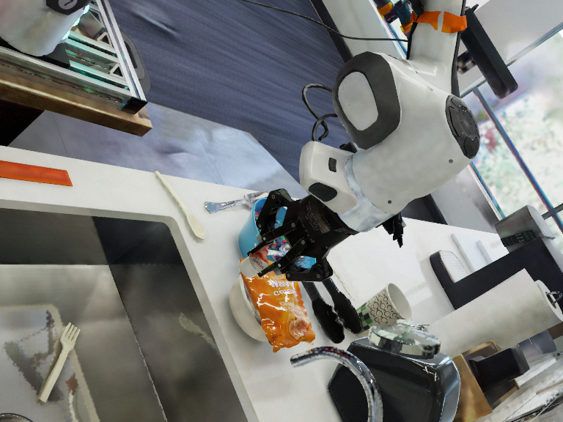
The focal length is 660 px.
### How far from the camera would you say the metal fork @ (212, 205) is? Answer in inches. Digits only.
47.7

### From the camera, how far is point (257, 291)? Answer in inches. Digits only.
41.1

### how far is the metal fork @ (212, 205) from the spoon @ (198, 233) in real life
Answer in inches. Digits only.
3.8

